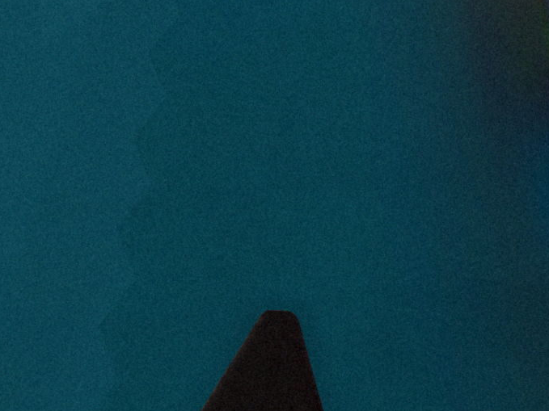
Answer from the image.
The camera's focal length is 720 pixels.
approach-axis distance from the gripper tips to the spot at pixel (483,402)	0.7 cm.
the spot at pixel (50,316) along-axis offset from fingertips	1.8 cm.
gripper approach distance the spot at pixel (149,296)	2.0 cm.
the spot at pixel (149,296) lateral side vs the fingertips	Left.
